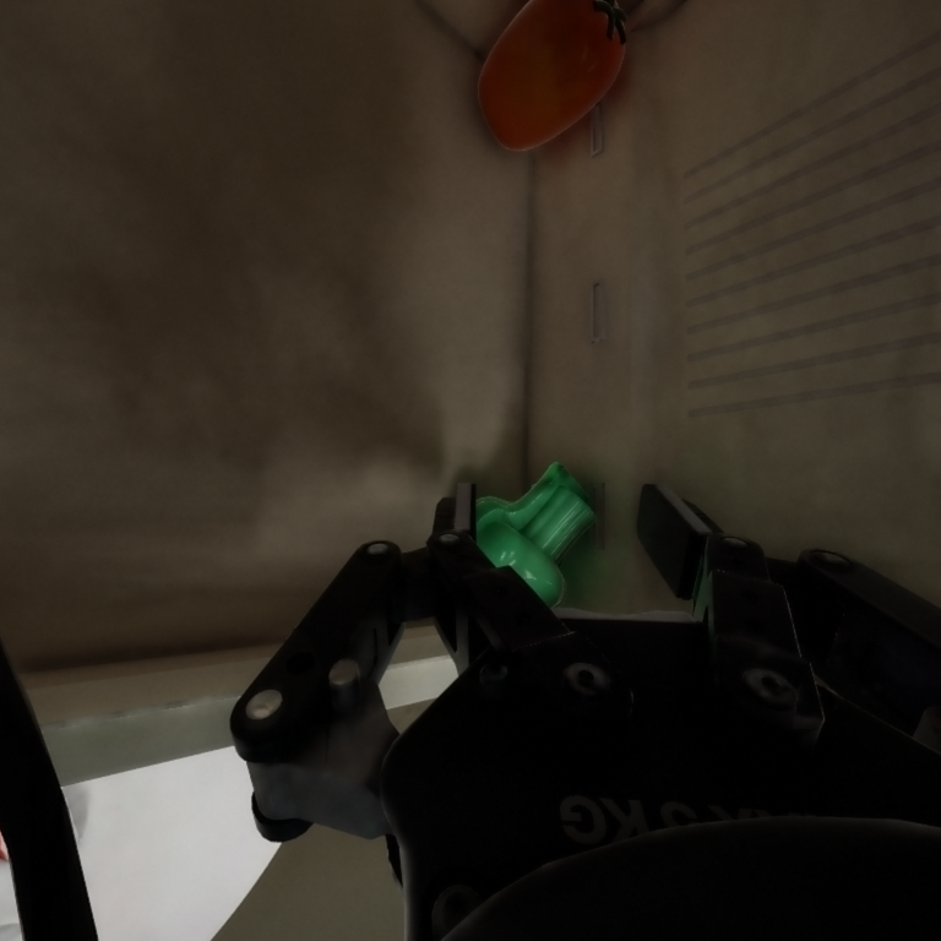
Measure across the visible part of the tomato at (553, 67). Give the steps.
Physical span ≈ 4.9 cm
Endpoints: (509, 23), (592, 106)
Span in pixels = √((592 − 509)² + (106 − 23)²) = 117 px
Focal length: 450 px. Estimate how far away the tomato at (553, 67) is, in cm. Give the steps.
Distance = focal length × physical span / span in pixels = 450 × 4.9 / 117 = 18.8 cm
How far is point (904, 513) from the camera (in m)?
0.122
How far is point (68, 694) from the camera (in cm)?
9.3
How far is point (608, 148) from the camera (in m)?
0.204
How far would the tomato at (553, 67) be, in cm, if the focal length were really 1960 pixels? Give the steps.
Distance = focal length × physical span / span in pixels = 1960 × 4.9 / 117 = 82.1 cm
